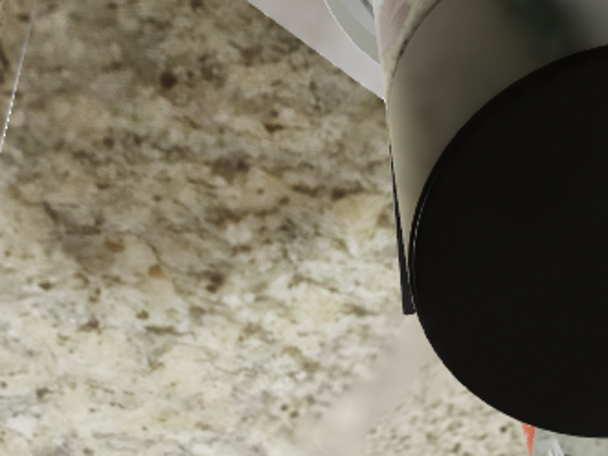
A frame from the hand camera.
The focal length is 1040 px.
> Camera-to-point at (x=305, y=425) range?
About 48.3 centimetres
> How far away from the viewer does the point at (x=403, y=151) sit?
About 13.4 centimetres
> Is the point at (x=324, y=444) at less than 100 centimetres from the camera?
Yes
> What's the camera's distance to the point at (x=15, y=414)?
About 48.5 centimetres
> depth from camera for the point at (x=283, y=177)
About 42.8 centimetres
